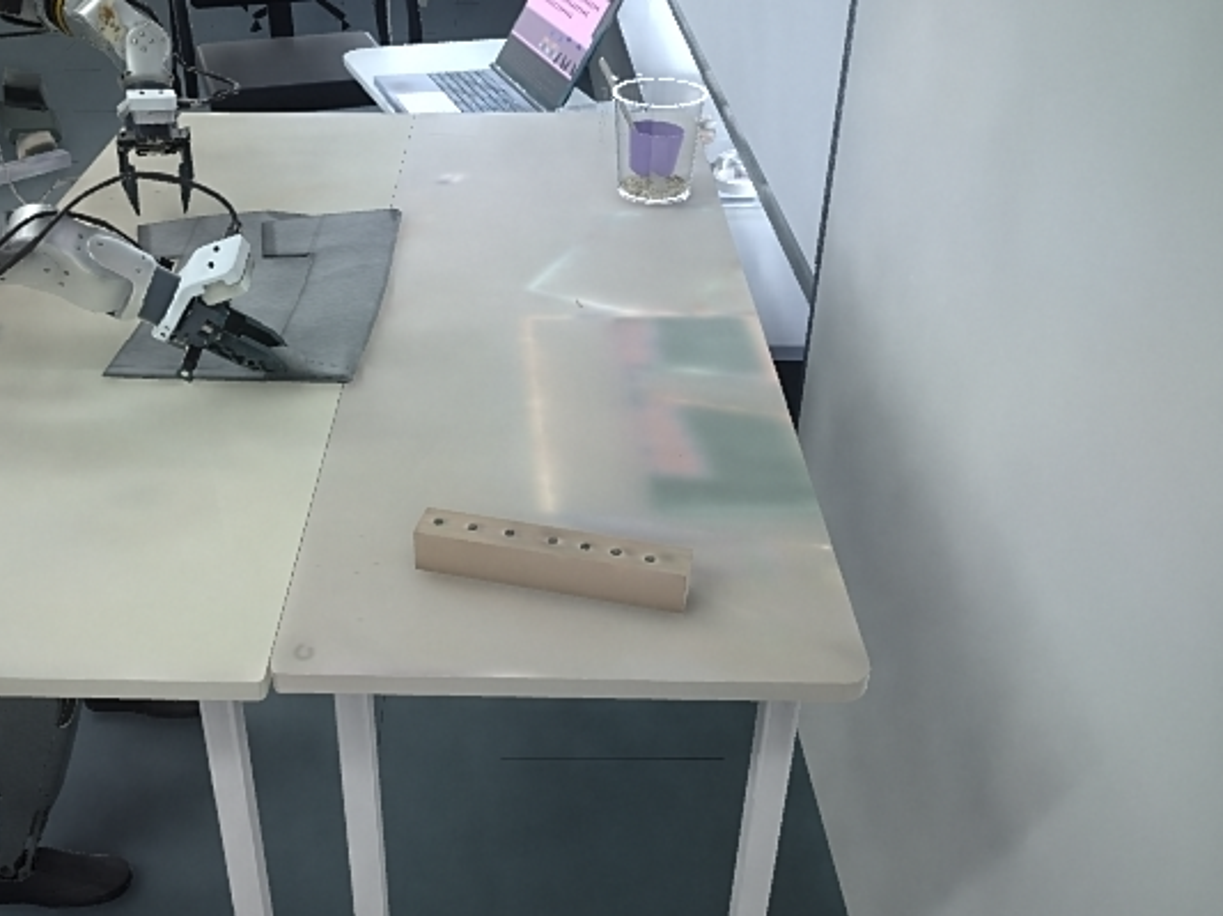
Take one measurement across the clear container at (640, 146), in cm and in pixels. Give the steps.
Physical span ≈ 14.8 cm
Edge pixels: (632, 199), (652, 78)
Span in the image = √((652 - 632)² + (199 - 78)²) = 123 px
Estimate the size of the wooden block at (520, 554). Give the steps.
Physical span ≈ 19.5 cm
Edge pixels: (413, 538), (690, 581)
Span in the image = √((690 - 413)² + (581 - 538)²) = 280 px
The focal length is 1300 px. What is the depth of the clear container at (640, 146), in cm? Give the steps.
Depth = focal length · physical span / span in the image = 1300 · 14.8 / 123 = 156.4 cm
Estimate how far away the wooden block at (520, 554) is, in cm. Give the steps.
Depth = focal length · physical span / span in the image = 1300 · 19.5 / 280 = 90.5 cm
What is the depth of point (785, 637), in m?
0.866
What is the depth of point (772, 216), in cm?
205.1
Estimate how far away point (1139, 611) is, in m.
0.874
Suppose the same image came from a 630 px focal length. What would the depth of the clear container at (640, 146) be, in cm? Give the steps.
Depth = focal length · physical span / span in the image = 630 · 14.8 / 123 = 75.8 cm
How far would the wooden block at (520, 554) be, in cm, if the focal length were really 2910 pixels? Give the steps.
Depth = focal length · physical span / span in the image = 2910 · 19.5 / 280 = 202.7 cm
